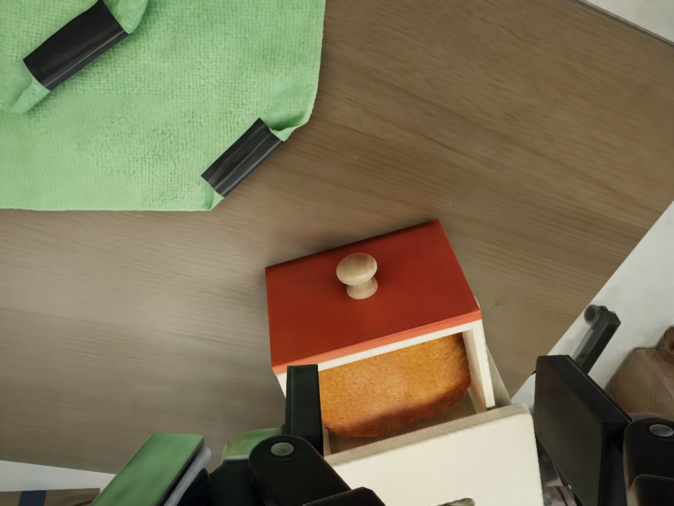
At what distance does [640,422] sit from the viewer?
127 millimetres

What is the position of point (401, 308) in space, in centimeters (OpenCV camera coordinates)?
(3.5, 3.0, 37.4)

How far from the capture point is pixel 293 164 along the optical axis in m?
0.394

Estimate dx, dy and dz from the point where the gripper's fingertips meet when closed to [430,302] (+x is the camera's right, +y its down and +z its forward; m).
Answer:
(0.028, -0.007, 0.200)

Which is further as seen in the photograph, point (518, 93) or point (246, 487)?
point (518, 93)

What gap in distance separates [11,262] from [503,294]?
319mm

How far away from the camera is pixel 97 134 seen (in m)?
0.363

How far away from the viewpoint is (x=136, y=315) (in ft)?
1.465

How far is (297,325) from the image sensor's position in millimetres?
384

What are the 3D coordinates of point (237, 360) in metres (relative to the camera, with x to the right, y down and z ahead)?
(-0.070, 0.075, 0.484)

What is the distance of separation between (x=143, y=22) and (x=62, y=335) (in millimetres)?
219

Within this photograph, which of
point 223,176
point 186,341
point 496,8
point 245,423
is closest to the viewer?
point 496,8

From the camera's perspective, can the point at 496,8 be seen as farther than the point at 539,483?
No

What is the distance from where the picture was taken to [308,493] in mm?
108

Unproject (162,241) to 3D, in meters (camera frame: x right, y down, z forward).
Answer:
(-0.105, -0.007, 0.414)

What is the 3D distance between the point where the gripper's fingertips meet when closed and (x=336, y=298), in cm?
22.3

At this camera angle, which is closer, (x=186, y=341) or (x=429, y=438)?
(x=429, y=438)

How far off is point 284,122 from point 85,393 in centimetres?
25.0

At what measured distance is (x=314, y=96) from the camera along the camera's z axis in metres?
0.360

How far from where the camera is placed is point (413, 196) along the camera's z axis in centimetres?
42.0

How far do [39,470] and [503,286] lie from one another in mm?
1495

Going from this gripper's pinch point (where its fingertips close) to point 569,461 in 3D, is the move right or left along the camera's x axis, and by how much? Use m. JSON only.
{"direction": "right", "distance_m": 0.029}

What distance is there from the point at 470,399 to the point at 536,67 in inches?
8.74

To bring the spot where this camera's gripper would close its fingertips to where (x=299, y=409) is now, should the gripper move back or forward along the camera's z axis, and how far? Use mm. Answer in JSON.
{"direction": "back", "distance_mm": 32}

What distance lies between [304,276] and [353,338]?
6.9cm

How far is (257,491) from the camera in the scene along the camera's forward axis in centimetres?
11.8

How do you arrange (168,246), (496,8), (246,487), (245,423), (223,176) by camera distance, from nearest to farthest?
(246,487) → (496,8) → (223,176) → (168,246) → (245,423)
